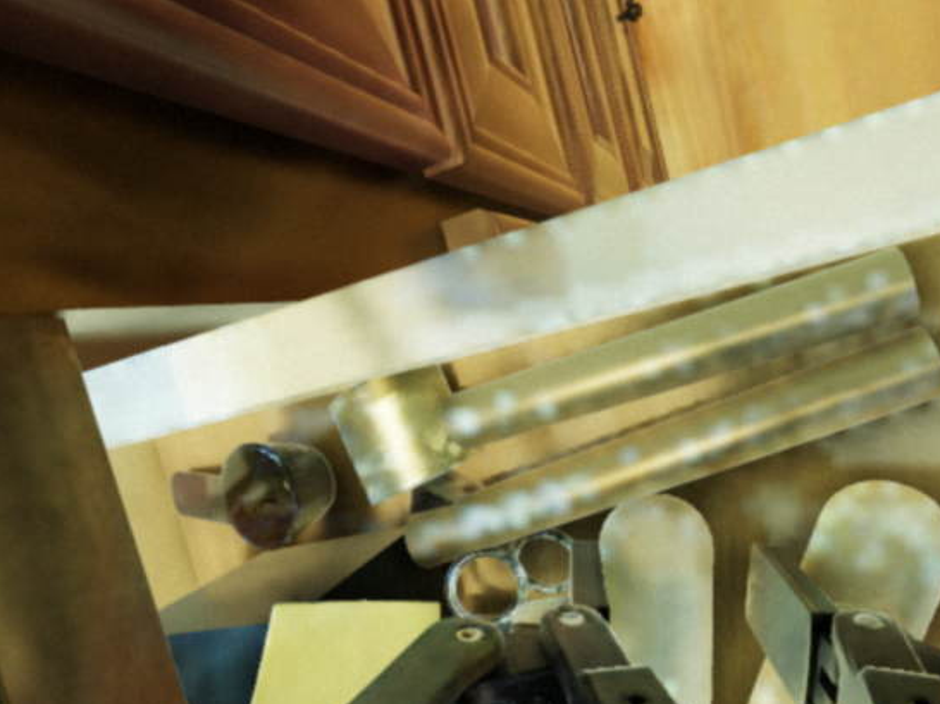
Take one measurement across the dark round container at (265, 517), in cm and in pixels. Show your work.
Real size ≈ 3.3 cm
Edges: (236, 447), (278, 548)
Size in pixels = √((278 − 236)² + (548 − 447)²) = 109 px
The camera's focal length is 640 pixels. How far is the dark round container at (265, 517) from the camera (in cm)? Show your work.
Distance = focal length × real size ÷ size in pixels = 640 × 3.3 ÷ 109 = 19.4 cm
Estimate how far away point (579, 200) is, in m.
0.355
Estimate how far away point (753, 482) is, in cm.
16.7
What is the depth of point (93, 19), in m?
0.104
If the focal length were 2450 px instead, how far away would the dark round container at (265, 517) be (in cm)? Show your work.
Distance = focal length × real size ÷ size in pixels = 2450 × 3.3 ÷ 109 = 74.2 cm
